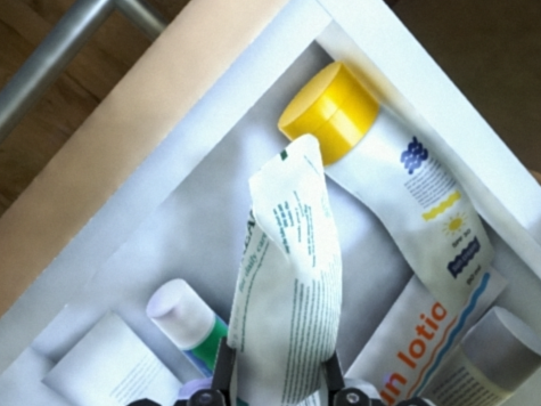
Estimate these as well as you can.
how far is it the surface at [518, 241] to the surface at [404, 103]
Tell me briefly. Estimated: 10.4 centimetres.
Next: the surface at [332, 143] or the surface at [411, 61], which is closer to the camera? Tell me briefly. The closer one is the surface at [411, 61].
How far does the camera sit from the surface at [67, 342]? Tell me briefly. Around 22.6 centimetres.
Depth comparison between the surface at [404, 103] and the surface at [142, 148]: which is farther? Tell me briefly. The surface at [404, 103] is more distant.
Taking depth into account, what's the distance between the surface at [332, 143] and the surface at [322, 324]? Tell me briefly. Looks like 7.1 centimetres.
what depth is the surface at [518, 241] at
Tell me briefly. Maybe 20.4 centimetres.
